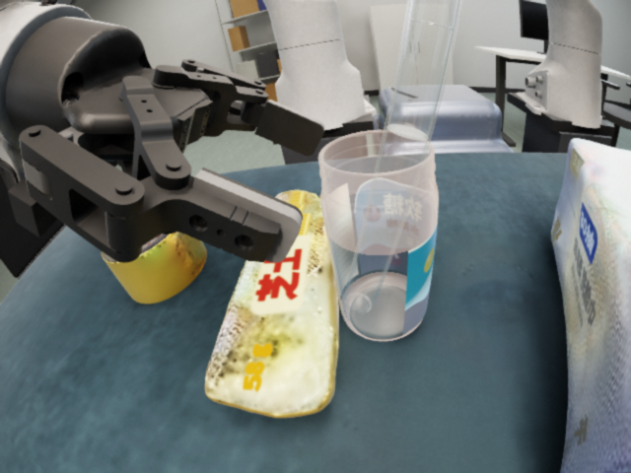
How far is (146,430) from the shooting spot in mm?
143

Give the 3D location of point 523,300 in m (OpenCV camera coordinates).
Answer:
(0.145, 0.044, 0.172)

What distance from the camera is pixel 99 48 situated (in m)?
0.089

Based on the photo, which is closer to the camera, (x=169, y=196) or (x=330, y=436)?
(x=169, y=196)

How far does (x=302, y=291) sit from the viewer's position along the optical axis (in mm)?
154

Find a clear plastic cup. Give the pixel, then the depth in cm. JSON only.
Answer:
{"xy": [374, 216], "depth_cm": 11.5}

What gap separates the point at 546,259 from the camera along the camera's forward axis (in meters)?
0.193

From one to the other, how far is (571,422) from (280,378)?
0.148 m

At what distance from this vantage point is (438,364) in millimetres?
155

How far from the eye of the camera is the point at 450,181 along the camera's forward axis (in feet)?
1.001

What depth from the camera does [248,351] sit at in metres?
0.129

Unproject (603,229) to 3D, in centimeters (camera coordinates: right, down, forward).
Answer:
(13.2, -0.3, 9.2)

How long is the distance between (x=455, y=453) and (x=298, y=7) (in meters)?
0.513

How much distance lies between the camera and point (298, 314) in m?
0.143

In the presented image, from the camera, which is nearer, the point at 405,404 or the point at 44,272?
the point at 405,404

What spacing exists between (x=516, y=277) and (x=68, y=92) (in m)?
0.291

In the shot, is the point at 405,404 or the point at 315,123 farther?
the point at 315,123

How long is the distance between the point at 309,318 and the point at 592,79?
603 mm
